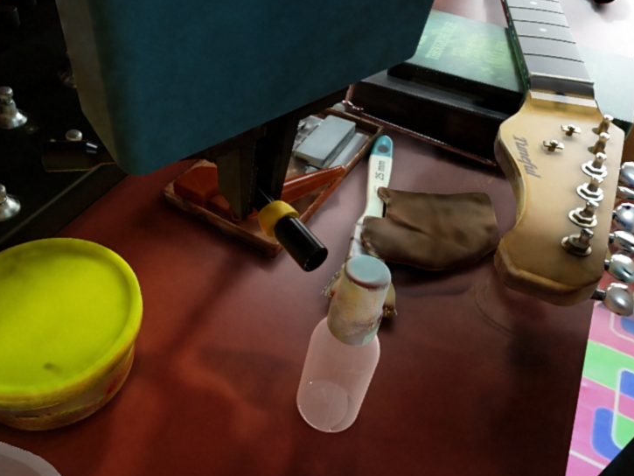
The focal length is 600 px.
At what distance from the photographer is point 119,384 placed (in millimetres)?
293

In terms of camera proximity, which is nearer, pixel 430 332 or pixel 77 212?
pixel 430 332

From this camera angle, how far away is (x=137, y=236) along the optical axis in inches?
14.75

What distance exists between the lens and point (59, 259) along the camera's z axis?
0.301m

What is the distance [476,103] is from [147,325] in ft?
0.998

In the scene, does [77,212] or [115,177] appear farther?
[115,177]

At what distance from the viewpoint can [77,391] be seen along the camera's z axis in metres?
0.255

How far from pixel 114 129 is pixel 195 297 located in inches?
6.80

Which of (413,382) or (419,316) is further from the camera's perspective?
(419,316)

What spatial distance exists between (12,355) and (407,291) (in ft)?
0.726

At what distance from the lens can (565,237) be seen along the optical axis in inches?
12.48

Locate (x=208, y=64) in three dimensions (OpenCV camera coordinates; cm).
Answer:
(-3.5, -5.5, 18.4)

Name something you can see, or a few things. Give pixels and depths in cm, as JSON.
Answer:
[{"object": "brown rag", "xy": [452, 238], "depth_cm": 39.5}, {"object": "translucent pink bottle", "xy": [326, 405], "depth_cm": 28.0}, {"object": "electric guitar", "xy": [529, 148], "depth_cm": 37.8}]

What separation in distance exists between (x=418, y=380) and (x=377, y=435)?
4.1 cm

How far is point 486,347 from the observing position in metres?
0.347

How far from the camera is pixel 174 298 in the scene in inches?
13.51

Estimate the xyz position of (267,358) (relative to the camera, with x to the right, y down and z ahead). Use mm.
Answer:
(-28, 64, 323)

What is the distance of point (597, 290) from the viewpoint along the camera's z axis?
1.037ft
